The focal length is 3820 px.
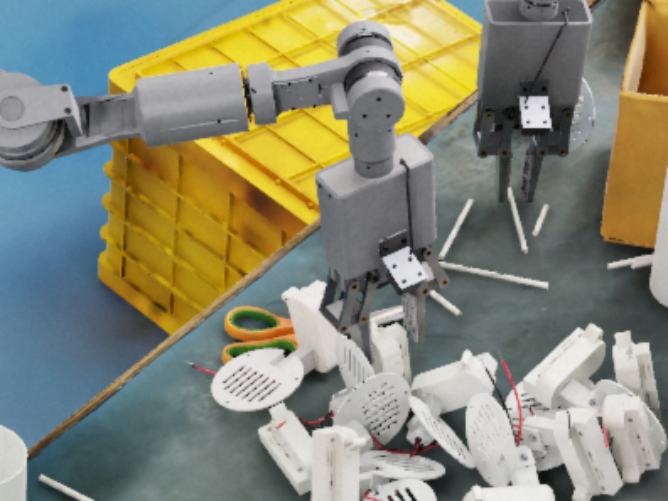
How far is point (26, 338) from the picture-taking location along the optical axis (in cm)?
478.9

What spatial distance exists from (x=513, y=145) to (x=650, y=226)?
0.206 m

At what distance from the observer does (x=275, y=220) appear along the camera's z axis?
4.551 meters

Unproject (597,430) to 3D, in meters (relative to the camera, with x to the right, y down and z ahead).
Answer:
(0.227, 0.155, 3.285)

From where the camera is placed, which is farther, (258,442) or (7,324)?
(7,324)

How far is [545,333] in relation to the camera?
351.0cm

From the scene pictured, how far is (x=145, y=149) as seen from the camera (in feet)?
15.507

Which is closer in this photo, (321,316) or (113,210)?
(321,316)

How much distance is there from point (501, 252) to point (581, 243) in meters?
0.079

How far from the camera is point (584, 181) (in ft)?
12.181

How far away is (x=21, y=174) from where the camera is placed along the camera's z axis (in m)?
5.075

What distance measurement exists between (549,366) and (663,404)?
0.432 feet

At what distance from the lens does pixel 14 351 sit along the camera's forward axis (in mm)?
4765

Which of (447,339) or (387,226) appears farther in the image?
(447,339)

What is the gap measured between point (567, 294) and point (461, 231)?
0.132m

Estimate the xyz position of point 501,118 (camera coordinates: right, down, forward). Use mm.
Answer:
(158, -124, 3594)

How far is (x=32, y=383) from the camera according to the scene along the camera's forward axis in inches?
185.66
